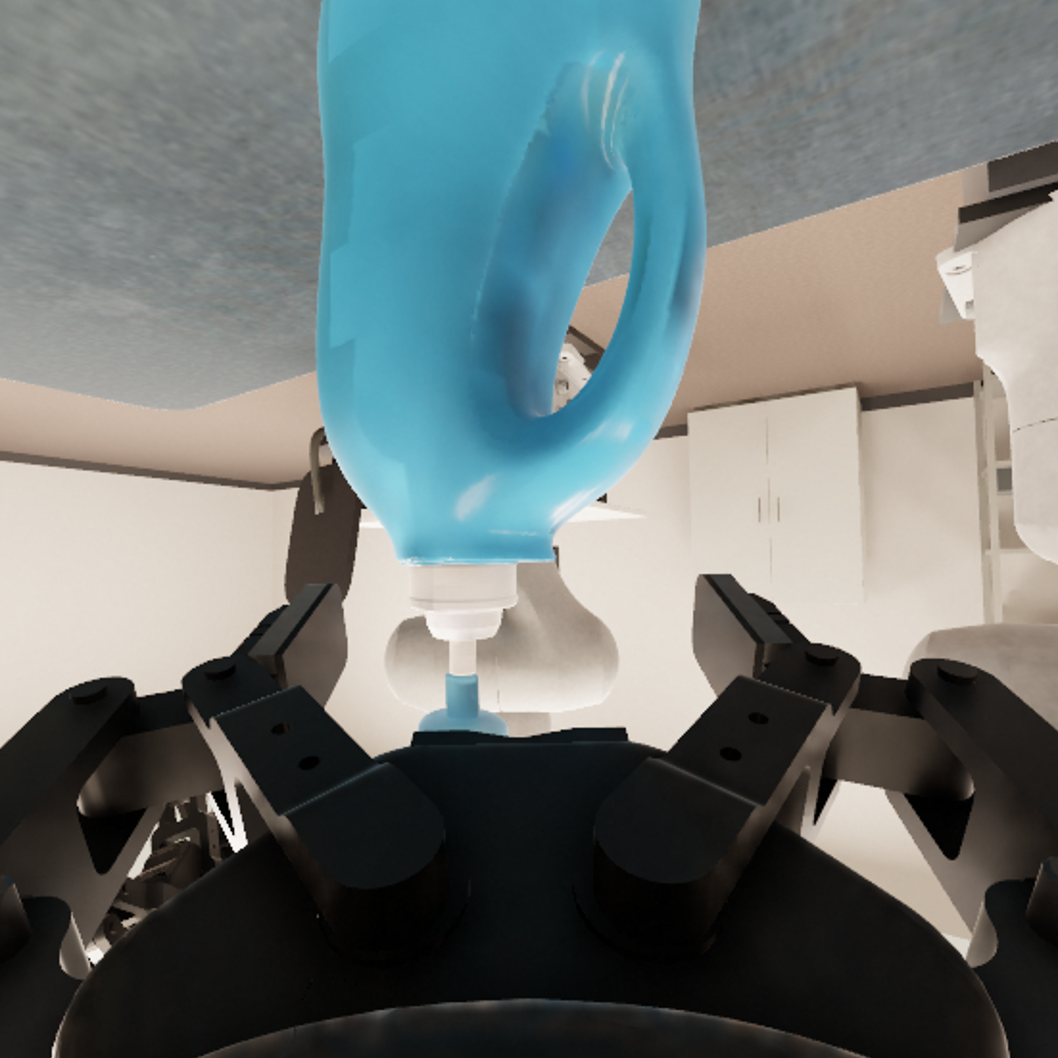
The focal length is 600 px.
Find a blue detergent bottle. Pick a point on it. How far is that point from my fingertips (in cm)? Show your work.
Where the fingertips would meet: pixel (518, 605), depth ≈ 15.3 cm
Blue detergent bottle: pixel (438, 121), depth ≈ 18.1 cm
Ahead = object depth − fingertip depth = 18.1 − 15.3 = 2.8 cm
Right of the fingertips ≈ -2.3 cm
Down from the fingertips ≈ -14.2 cm
Distance = √(ahead² + right² + down²) = √(2.8² + (-2.3)² + (-14.2)²) = 14.7 cm
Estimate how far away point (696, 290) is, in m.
0.178
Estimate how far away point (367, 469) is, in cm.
19.4
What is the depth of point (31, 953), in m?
0.064
